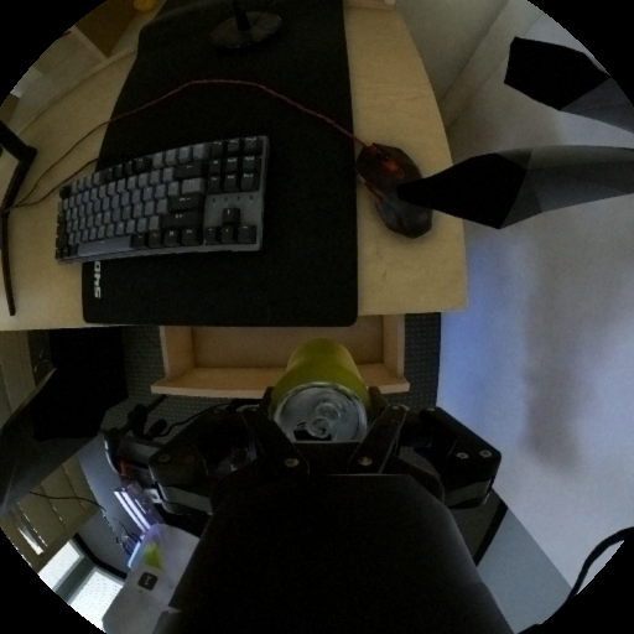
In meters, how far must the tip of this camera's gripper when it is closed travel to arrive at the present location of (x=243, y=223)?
0.19

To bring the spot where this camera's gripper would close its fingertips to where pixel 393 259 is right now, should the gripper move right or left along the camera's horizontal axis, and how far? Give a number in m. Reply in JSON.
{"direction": "right", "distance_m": 0.081}

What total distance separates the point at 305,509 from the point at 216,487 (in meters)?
0.05

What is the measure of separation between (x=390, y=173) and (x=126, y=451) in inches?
22.96

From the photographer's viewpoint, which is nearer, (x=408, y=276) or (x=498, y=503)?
(x=408, y=276)

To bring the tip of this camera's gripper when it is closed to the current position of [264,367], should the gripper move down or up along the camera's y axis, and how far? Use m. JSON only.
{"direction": "down", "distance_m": 0.031}

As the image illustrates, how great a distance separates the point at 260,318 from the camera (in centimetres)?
28.4

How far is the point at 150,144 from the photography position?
0.865 feet

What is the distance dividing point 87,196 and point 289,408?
38.8cm

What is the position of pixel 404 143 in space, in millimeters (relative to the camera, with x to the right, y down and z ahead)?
(108, -216, 264)

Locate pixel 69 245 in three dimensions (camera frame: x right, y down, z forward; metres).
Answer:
(-0.370, -0.107, 0.258)

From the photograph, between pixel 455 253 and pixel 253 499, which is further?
pixel 455 253

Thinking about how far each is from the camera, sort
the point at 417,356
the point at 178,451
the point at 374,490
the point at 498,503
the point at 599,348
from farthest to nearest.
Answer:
the point at 498,503 > the point at 417,356 > the point at 599,348 > the point at 178,451 > the point at 374,490

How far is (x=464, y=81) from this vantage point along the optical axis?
56.7 cm

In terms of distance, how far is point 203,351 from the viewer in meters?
0.45

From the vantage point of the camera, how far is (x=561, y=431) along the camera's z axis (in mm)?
347

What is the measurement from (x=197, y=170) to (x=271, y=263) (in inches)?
5.39

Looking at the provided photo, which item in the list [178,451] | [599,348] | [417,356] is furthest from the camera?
[417,356]

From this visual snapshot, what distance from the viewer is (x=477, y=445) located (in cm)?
8.6

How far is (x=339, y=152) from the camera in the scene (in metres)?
0.26

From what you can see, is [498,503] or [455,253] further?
[498,503]

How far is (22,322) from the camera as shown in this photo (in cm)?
30.0

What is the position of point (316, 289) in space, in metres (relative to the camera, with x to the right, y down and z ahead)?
(-0.001, -0.030, 0.280)

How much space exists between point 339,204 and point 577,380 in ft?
1.82

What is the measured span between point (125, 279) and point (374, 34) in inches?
21.42

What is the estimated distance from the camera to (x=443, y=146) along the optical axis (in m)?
0.26

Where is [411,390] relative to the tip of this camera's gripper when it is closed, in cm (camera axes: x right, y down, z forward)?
(41.3, 26.6, 88.9)
